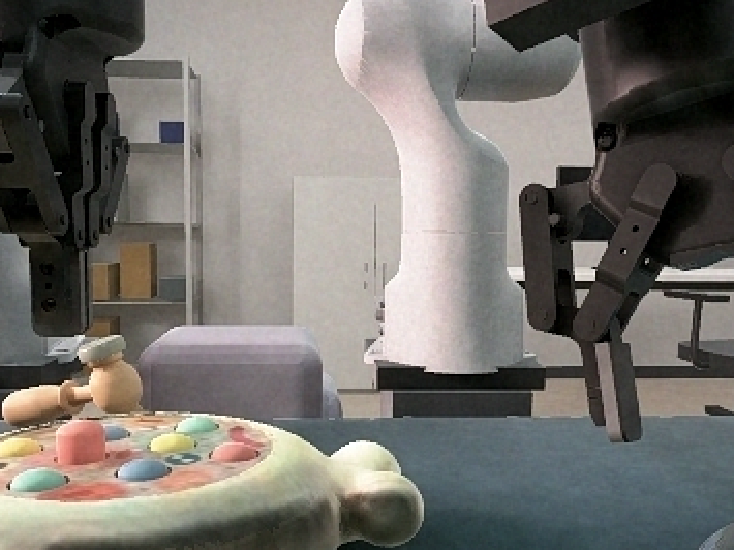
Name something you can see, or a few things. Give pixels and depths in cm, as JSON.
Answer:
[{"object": "wooden mallet", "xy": [120, 383], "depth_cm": 51.9}]

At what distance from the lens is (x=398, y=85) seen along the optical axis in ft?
2.395

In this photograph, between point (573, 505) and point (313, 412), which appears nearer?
point (573, 505)

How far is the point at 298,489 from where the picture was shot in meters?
0.308

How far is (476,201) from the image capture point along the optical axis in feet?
2.408

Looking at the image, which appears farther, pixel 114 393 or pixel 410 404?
pixel 410 404

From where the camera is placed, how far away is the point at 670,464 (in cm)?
49.6

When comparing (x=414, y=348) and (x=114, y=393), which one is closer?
(x=114, y=393)

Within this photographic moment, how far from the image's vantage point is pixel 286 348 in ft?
2.683

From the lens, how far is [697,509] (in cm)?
41.2

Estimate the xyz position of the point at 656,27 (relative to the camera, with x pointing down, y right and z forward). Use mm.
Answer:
(-82, 96, 252)

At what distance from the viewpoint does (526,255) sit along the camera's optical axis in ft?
0.976

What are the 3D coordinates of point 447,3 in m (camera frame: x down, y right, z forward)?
(-0.260, 0.077, 0.726)

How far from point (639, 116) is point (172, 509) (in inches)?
8.81

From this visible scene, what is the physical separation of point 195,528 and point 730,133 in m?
0.236

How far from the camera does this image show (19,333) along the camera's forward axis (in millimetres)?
729

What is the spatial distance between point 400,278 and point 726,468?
0.370 meters

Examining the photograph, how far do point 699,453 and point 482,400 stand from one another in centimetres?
23.9
